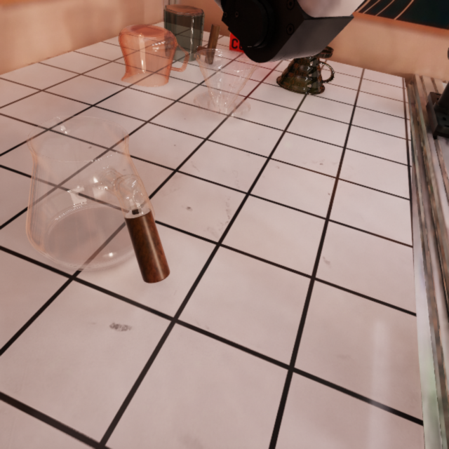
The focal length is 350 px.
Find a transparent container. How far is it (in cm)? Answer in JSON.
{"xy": [151, 64], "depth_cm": 61.2}
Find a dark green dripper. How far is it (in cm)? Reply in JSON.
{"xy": [297, 74], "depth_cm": 70.9}
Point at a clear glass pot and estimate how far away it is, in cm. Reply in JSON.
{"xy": [114, 219], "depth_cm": 28.5}
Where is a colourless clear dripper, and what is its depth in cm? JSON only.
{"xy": [224, 66], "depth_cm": 60.1}
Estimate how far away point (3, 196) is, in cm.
37.5
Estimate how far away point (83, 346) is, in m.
0.260
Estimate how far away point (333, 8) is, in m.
0.260
